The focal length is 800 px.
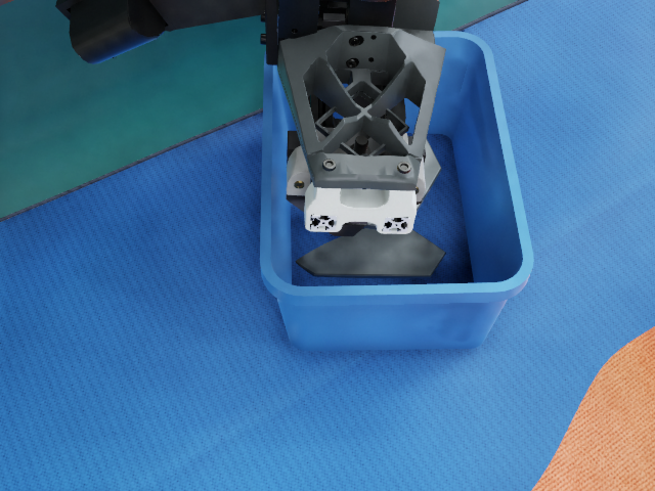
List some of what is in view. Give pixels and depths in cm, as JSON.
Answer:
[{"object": "blue bin", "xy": [463, 110], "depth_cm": 48.1}]

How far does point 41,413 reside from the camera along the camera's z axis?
395mm

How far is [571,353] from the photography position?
16.79 inches

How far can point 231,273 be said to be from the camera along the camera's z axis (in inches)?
17.54

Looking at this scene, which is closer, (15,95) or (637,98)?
(15,95)

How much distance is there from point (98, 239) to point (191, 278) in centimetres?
5.9

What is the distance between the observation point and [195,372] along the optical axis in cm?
41.4

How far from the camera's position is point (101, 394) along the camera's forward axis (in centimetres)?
40.3

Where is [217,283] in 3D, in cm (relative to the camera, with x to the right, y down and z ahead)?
(-6.1, 2.1, 44.1)

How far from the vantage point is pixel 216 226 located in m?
0.460

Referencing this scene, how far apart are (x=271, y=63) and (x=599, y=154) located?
9.75 inches

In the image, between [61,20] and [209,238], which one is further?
[209,238]

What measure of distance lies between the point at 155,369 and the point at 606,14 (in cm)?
38.9

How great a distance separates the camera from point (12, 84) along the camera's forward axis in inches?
16.60

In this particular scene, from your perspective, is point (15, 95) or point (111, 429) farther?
point (15, 95)

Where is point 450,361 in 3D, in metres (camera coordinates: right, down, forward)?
(0.065, 0.061, 0.421)

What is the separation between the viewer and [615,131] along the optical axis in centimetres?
50.2

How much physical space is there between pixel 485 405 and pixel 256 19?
260 mm
